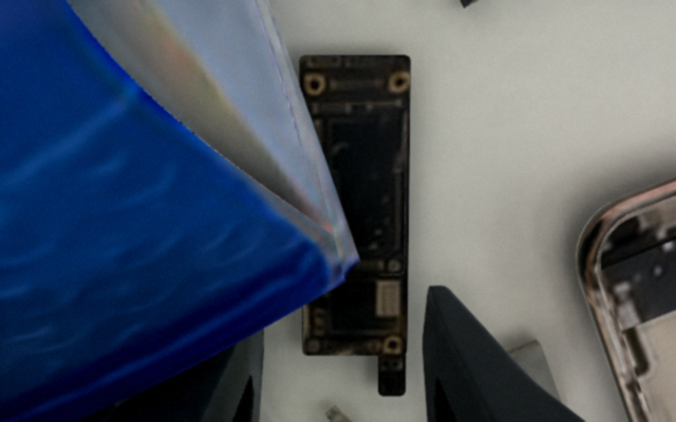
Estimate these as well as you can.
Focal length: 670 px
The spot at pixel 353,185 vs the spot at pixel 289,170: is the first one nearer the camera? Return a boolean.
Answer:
false
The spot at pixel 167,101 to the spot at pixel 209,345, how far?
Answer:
0.026 m
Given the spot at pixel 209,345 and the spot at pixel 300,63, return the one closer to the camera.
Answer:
the spot at pixel 209,345
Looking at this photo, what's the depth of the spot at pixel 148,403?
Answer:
0.071 m
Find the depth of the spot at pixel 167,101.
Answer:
0.071 m
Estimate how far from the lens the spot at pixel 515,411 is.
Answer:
0.070 m
